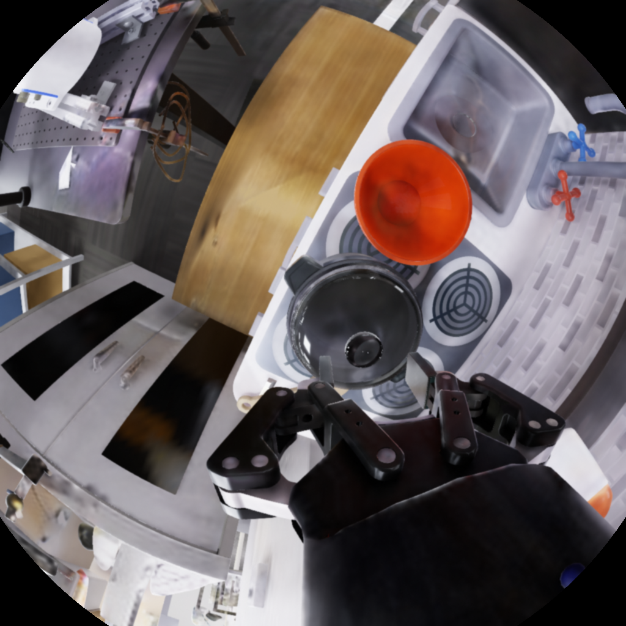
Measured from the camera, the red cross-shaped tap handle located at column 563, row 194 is 16.4 cm away.
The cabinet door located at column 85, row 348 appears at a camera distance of 56.3 cm.
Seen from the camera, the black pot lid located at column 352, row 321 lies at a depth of 20.1 cm.
